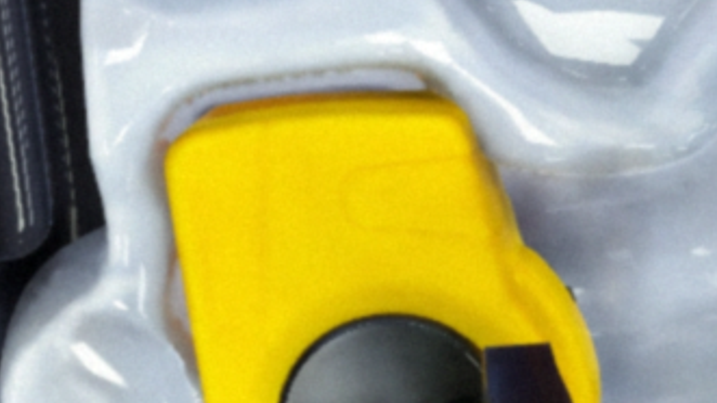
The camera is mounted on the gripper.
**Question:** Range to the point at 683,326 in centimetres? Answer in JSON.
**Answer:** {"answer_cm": 24.0}

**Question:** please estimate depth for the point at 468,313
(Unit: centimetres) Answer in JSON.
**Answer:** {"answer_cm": 20.6}

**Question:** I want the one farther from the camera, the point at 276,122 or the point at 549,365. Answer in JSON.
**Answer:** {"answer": "point at 276,122"}

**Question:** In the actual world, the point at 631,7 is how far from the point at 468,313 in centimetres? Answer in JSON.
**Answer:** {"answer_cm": 5.0}

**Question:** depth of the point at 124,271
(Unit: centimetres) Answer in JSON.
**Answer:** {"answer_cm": 20.9}

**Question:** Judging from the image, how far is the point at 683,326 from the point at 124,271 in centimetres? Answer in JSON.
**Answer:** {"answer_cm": 8.6}

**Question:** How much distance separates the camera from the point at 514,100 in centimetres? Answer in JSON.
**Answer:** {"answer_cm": 20.5}

